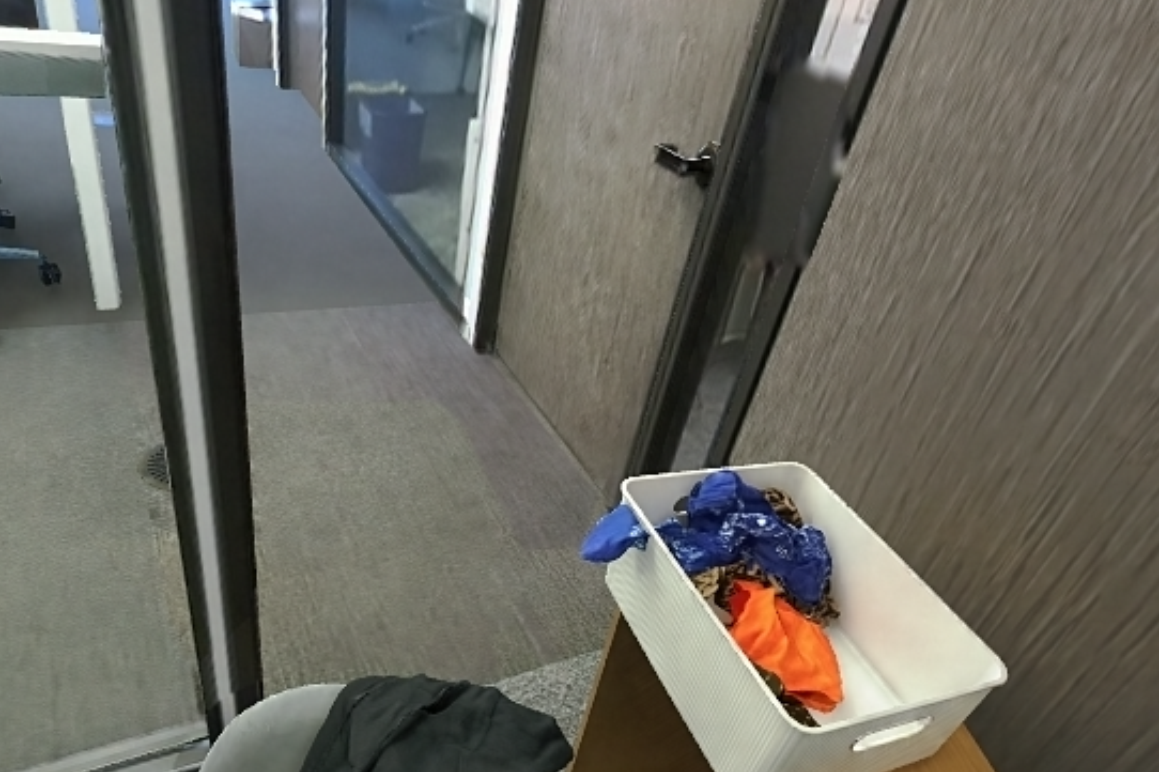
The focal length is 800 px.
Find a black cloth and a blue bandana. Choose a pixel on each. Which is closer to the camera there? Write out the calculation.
Black cloth: pixel (409, 736), depth ≈ 62.7 cm
Blue bandana: pixel (717, 507), depth ≈ 101.8 cm
Compare the depths: 62.7 < 101.8
Answer: black cloth
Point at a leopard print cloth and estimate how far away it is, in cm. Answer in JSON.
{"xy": [824, 612], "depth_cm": 103.6}
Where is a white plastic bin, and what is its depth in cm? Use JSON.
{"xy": [929, 676], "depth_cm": 91.8}
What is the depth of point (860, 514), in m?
1.248
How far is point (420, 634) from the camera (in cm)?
176.9
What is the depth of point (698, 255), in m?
1.683
